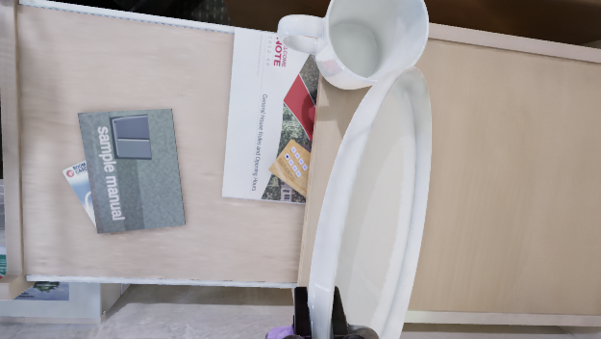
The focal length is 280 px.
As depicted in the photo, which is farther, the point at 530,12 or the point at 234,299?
the point at 234,299

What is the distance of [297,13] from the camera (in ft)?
1.763

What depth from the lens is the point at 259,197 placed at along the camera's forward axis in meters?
0.382

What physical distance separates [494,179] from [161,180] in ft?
1.452

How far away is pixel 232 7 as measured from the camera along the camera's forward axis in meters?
0.544

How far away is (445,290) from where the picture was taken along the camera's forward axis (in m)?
0.399

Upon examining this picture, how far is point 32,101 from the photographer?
33.5 centimetres

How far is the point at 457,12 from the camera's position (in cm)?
47.1

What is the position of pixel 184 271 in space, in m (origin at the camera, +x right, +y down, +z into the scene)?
(-0.160, 0.139, 0.387)

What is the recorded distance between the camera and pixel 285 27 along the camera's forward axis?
0.794ft

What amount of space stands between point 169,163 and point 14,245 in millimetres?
217

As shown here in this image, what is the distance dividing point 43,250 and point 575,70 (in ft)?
2.398

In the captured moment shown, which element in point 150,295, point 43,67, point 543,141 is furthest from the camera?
point 150,295

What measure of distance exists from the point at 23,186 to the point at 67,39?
0.189 metres

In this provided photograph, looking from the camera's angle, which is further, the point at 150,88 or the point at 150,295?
the point at 150,295

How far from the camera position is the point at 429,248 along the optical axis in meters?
0.386

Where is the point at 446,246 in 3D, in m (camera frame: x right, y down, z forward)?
(0.200, 0.105, 0.389)
